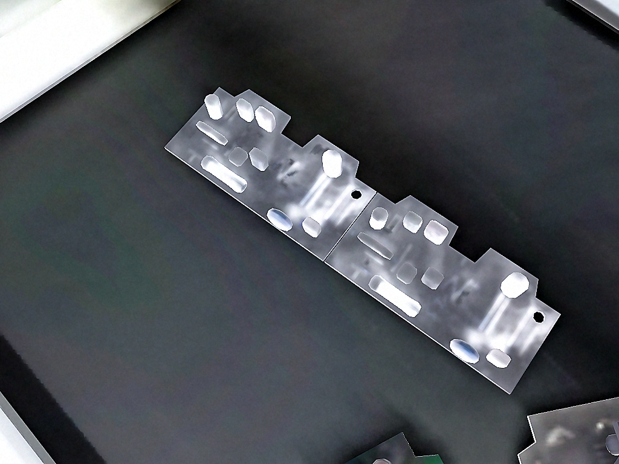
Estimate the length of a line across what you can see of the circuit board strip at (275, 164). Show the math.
Physical size ≈ 7.7 cm
Opposite edges: (198, 109), (354, 221)
Apparent size = √((354 − 198)² + (221 − 109)²) = 192 px
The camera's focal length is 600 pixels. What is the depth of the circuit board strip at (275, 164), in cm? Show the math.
Distance = focal length × physical size ÷ apparent size = 600 × 7.7 ÷ 192 = 24.1 cm
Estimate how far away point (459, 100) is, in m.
0.237
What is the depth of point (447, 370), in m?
0.203
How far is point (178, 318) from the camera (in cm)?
21.2
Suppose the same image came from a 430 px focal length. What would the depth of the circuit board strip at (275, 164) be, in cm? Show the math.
Distance = focal length × physical size ÷ apparent size = 430 × 7.7 ÷ 192 = 17.2 cm
